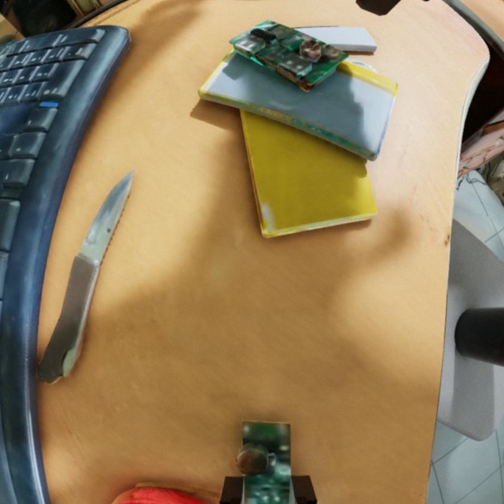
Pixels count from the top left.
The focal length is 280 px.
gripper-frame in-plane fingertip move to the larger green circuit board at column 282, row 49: 0.9 centimetres right, 21.5 centimetres up.
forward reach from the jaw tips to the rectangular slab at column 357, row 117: 1.6 centimetres.
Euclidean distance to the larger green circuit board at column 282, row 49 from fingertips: 21.6 centimetres.
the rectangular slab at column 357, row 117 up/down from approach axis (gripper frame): 17.3 centimetres up.
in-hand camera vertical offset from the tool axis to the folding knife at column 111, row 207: 13.0 centimetres up.
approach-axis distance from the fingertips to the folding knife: 2.8 centimetres.
